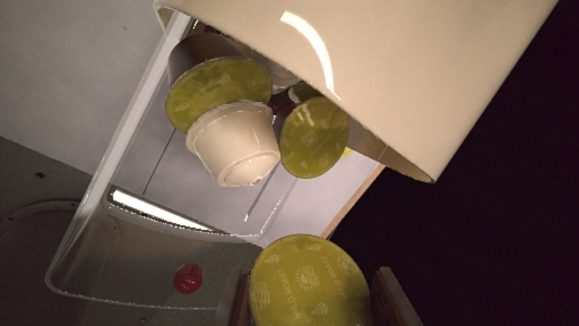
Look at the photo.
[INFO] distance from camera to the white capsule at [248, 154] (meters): 0.108
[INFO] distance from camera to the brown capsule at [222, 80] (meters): 0.097
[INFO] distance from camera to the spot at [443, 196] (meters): 1.035
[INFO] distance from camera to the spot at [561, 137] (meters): 0.809
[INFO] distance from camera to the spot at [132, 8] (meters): 0.183
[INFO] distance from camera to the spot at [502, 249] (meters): 0.872
